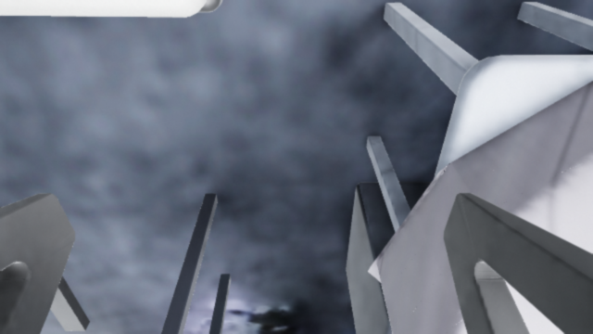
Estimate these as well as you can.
At what distance from the camera does the draped cloth @ <506, 145> appear?
(A) 22.5 centimeters
(B) 33.3 centimeters
=> (B) 33.3 centimeters
Find the depth of pixel <83, 271>.
(A) 180.6 centimeters
(B) 297.0 centimeters
(C) 109.8 centimeters
(D) 66.8 centimeters
=> (C) 109.8 centimeters
Compare pixel <63, 48> with pixel <171, 198>: which one is closer to the camera?
(A) pixel <63, 48>
(B) pixel <171, 198>
=> (A) pixel <63, 48>
Compare the depth of pixel <431, 140> and pixel <293, 321>; which is closer to the camera?
(A) pixel <293, 321>
(B) pixel <431, 140>
=> (B) pixel <431, 140>
Report the depth value at pixel <131, 117>.
(A) 135.9 centimeters
(B) 79.4 centimeters
=> (B) 79.4 centimeters
Give the depth of pixel <432, 82> relative to the camera.
(A) 75.5 centimeters
(B) 44.1 centimeters
(C) 129.2 centimeters
(D) 25.8 centimeters
=> (A) 75.5 centimeters
Distance of the draped cloth @ <506, 145> relative to pixel <83, 271>?
(A) 120.7 centimeters
(B) 458.5 centimeters
(C) 235.3 centimeters
(D) 61.9 centimeters
=> (A) 120.7 centimeters
